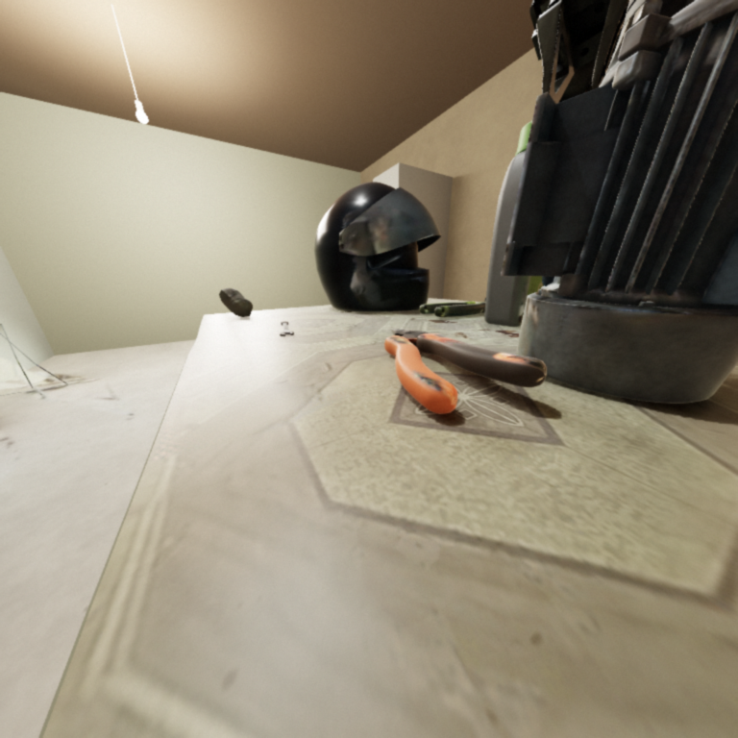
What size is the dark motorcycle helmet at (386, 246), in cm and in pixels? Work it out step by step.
True span ~ 29.4 cm
Opposite edges: (314, 246), (428, 246)
Apparent span = 428 - 314 = 114 px
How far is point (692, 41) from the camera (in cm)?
11.0
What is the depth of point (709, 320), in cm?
12.3
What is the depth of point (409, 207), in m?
0.488
